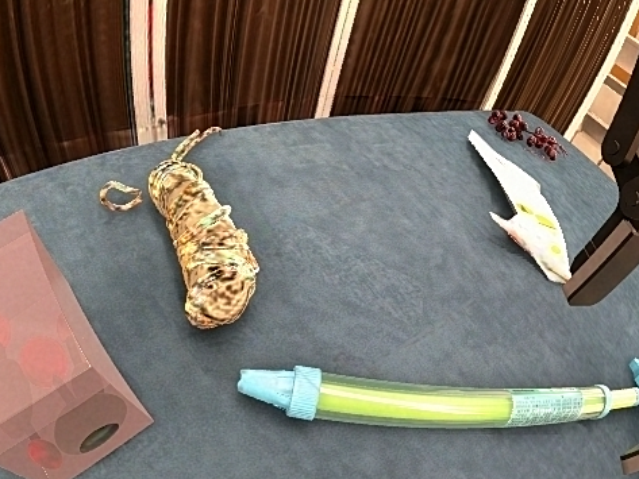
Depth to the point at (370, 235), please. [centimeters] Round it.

31

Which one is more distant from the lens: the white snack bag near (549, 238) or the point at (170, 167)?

white snack bag near (549, 238)

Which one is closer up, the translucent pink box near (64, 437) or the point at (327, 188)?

translucent pink box near (64, 437)

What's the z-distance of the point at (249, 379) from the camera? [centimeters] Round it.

18

